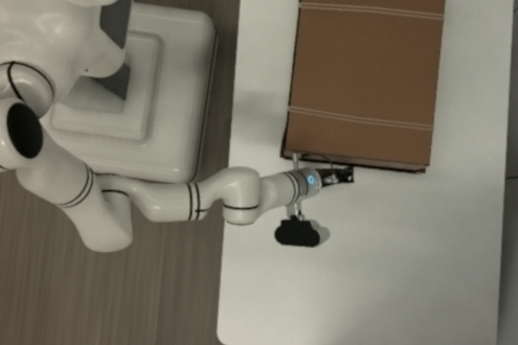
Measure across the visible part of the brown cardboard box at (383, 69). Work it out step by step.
True size ≈ 28.5 cm
Edge pixels: (293, 60), (438, 75)
Apparent size = √((438 − 293)² + (75 − 60)²) = 146 px
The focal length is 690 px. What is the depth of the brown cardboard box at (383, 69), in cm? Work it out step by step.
Depth = focal length × true size ÷ apparent size = 690 × 28.5 ÷ 146 = 134.7 cm
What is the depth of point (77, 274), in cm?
220.5
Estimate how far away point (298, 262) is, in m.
1.477
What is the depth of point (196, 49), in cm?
195.1
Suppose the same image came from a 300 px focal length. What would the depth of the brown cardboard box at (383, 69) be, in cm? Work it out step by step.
Depth = focal length × true size ÷ apparent size = 300 × 28.5 ÷ 146 = 58.6 cm
